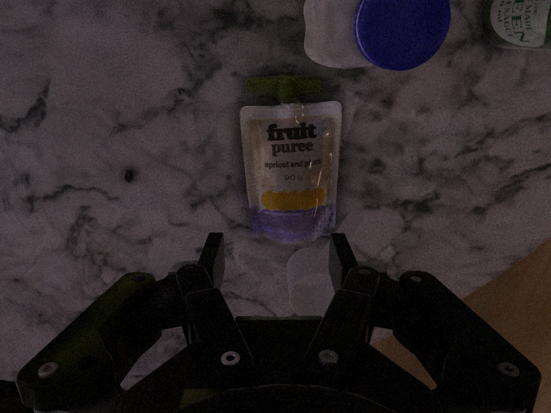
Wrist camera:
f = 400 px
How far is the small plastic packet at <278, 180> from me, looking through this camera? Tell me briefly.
Around 309 millimeters.
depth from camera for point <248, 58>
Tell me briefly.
The depth is 299 millimeters.
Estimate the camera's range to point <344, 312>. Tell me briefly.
Looks like 123 millimeters.
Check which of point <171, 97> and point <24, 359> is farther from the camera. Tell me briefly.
It's point <24, 359>.
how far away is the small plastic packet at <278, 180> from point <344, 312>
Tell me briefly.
Just about 195 millimeters.
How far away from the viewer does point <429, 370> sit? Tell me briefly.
Approximately 138 millimeters.
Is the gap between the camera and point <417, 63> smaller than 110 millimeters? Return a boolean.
false
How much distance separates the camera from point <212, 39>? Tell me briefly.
Depth: 293 millimeters.
